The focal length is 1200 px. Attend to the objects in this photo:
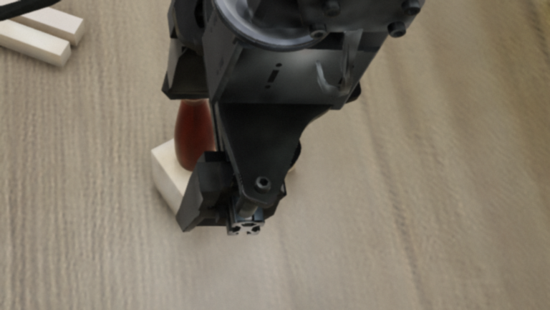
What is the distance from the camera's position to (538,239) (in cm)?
56.8

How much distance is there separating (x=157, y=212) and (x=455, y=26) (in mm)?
191

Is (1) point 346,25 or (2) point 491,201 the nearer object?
(1) point 346,25

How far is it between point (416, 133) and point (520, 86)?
0.063 meters

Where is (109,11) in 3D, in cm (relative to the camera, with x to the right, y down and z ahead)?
(-8.7, -7.6, 63.0)

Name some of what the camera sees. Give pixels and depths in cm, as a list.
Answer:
- wooden bar [22, 41]: 60.4 cm

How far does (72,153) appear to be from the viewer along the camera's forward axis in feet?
1.910

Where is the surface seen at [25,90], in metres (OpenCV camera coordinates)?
(-0.125, -0.032, 0.601)

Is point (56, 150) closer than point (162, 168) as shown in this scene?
No

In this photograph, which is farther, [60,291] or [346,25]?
[60,291]

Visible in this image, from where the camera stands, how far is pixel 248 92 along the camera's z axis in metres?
0.383

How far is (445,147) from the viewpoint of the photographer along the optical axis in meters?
0.593

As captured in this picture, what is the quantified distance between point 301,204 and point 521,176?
110mm

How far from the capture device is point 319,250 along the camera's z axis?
1.837 ft

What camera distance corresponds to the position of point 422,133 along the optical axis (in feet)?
1.958

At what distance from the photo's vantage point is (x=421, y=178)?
1.913 ft

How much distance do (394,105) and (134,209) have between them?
0.466 ft

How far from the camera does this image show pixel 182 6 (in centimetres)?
41.0
